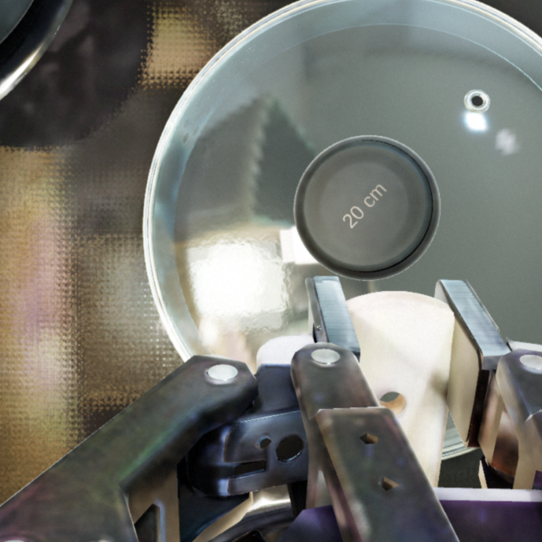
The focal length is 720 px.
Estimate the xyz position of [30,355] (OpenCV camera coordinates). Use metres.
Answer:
(-0.123, 0.043, 0.366)

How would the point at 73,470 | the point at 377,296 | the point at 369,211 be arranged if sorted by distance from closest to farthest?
1. the point at 73,470
2. the point at 377,296
3. the point at 369,211

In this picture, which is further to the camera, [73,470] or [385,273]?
[385,273]

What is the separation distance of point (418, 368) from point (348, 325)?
0.023m

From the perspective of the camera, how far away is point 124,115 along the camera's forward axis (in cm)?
36.3

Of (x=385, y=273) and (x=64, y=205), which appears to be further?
(x=64, y=205)

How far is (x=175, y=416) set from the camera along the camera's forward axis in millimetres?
108

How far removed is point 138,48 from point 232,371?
28.2 centimetres

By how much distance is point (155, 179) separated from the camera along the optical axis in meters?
0.322

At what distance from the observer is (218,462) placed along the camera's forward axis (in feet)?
0.396

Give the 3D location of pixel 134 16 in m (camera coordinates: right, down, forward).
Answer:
(-0.069, -0.130, 0.364)

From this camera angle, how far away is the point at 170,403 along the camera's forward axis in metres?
0.111

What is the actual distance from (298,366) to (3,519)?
54 millimetres

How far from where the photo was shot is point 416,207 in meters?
0.251

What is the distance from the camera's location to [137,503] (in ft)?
0.317

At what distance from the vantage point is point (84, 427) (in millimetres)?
359

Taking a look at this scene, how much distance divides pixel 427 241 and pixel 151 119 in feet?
0.559

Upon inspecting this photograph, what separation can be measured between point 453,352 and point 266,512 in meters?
0.211

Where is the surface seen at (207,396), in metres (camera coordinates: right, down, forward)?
(-0.010, 0.020, 0.113)

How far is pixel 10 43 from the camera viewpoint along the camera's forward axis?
41.4cm

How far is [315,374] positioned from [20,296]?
283 mm

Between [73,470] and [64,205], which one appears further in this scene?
[64,205]

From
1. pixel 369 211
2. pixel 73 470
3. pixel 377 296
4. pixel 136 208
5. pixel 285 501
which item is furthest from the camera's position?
pixel 136 208
